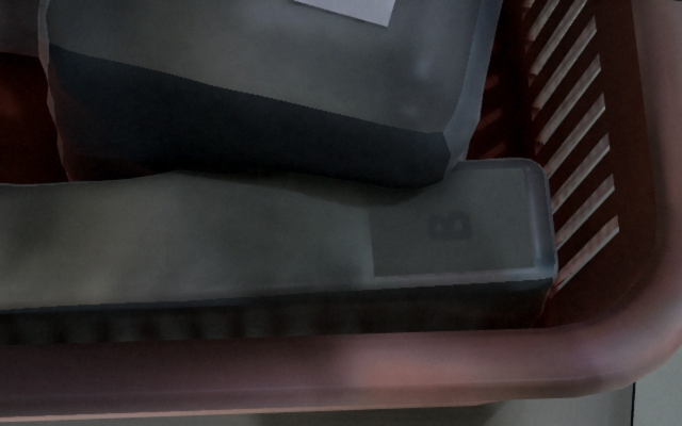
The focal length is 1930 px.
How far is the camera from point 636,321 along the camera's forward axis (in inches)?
15.84

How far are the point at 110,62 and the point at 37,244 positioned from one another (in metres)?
0.043

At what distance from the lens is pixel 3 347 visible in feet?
1.292

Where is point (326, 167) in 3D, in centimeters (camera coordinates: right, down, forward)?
(-0.3, -1.0, 42.7)

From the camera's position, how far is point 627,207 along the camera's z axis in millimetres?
433

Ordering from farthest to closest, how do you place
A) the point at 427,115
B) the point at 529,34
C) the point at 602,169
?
1. the point at 529,34
2. the point at 602,169
3. the point at 427,115

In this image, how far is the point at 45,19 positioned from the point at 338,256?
0.269 feet

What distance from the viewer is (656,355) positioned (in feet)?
1.315

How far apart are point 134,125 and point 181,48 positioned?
0.089 ft

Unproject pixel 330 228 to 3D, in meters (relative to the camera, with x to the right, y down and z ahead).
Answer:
(-0.002, 0.003, 0.427)

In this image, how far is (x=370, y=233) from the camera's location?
1.402 ft

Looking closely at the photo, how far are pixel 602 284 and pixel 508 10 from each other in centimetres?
11.3

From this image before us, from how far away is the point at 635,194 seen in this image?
428 mm

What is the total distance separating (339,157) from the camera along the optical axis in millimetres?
422

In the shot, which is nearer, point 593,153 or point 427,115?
point 427,115

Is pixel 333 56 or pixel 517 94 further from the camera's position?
pixel 517 94

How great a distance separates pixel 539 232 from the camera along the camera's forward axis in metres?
0.431

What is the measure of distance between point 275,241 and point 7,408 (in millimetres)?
71

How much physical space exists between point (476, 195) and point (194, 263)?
65mm

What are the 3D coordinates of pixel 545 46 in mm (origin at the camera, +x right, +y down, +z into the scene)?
(53, -43, 498)

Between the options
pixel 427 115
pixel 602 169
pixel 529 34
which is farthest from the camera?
pixel 529 34

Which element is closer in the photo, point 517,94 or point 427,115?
point 427,115

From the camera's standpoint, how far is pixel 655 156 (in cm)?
41.9
